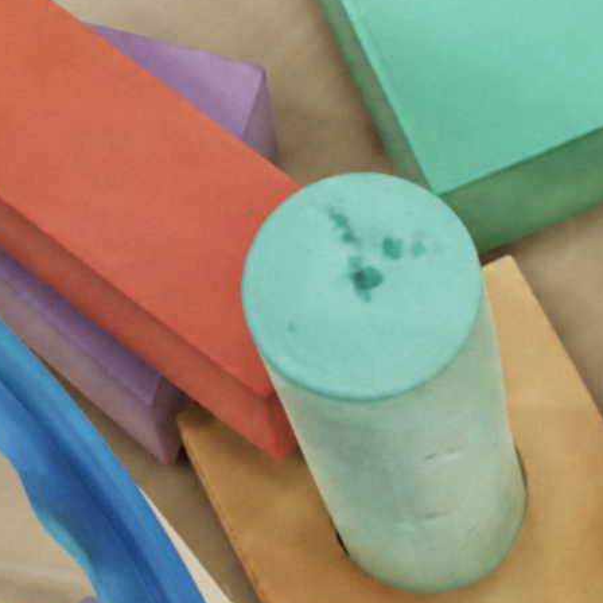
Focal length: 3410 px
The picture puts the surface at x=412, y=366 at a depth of 0.526 m.
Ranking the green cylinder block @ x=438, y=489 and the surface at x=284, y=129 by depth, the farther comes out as the surface at x=284, y=129.
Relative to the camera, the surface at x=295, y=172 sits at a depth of 0.709 m.
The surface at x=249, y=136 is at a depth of 0.677 m.
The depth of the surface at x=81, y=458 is 0.374 m.
